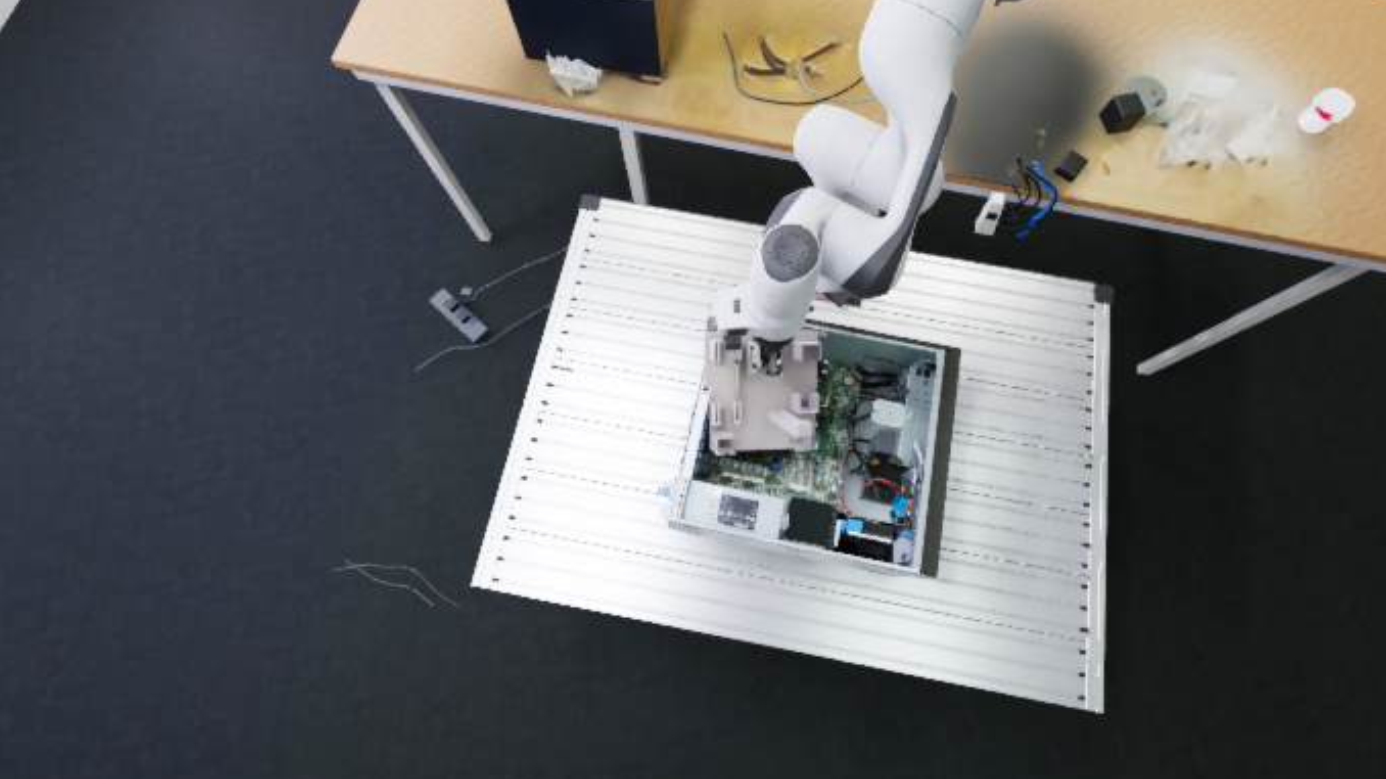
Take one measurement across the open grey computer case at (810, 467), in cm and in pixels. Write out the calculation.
True span ≈ 42.2 cm
Opposite edges: (793, 556), (838, 325)
Span in pixels = √((838 - 793)² + (556 - 325)²) = 235 px
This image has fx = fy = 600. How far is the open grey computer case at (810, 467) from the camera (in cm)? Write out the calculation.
Distance from the camera = focal length × true span / span in pixels = 600 × 42.2 / 235 = 107.7 cm
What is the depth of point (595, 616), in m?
1.870
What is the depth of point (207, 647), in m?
1.836
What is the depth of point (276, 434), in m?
2.016
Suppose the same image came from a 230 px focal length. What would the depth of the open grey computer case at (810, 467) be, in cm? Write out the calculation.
Distance from the camera = focal length × true span / span in pixels = 230 × 42.2 / 235 = 41.3 cm
